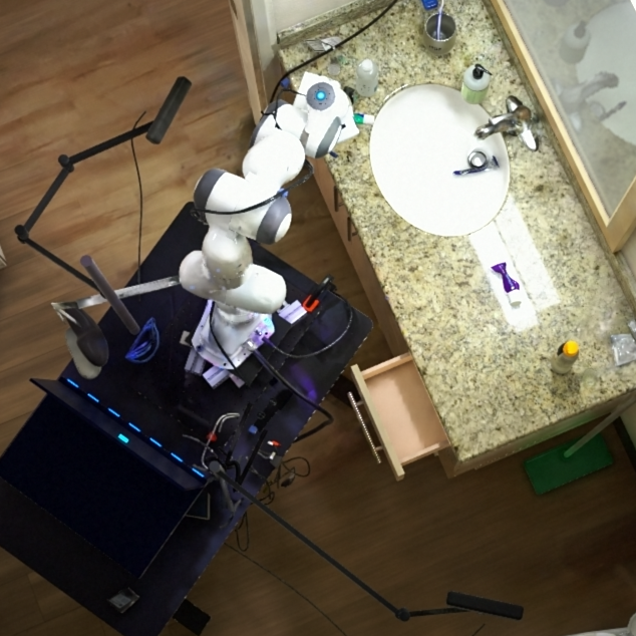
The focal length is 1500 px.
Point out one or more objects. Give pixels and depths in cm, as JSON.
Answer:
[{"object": "silvery packet", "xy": [623, 343], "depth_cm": 373.4}, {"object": "faucet", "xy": [522, 112], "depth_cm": 376.6}, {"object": "soap bottle", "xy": [471, 88], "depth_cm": 377.9}, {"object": "drawer", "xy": [400, 387], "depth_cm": 387.2}, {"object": "mop", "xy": [542, 474], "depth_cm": 447.8}, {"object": "black power cord", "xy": [330, 49], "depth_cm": 383.9}]

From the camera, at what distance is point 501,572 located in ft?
14.579

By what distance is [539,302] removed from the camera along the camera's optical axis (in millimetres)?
3768

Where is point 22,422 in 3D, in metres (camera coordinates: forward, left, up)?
(4.579, 0.903, -0.320)

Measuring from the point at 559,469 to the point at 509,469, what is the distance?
14.9 centimetres

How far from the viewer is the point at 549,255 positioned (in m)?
3.793

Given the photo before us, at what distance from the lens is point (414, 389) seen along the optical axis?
12.697ft

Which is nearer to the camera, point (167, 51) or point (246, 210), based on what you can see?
point (246, 210)

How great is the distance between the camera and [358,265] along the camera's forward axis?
4.429 metres

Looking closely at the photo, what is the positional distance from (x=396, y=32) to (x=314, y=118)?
1.912 feet

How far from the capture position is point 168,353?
3.871 m

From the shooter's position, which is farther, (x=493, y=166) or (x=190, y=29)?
(x=190, y=29)

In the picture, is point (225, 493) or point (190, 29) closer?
point (225, 493)

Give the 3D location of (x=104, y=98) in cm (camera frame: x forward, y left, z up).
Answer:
(479.8, 68.3, 70.2)

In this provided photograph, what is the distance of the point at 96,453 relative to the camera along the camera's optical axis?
12.096ft

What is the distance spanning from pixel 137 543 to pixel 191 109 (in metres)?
1.669

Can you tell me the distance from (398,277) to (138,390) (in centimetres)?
72.8

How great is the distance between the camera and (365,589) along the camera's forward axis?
11.629ft
